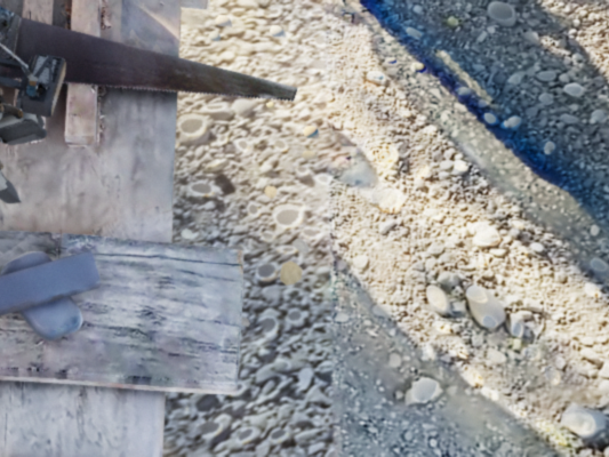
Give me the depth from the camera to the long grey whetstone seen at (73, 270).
About 1.8 metres
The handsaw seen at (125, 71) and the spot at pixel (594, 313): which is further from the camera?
The spot at pixel (594, 313)
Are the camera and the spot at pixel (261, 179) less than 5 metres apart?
Yes
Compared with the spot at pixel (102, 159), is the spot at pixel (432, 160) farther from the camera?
Yes
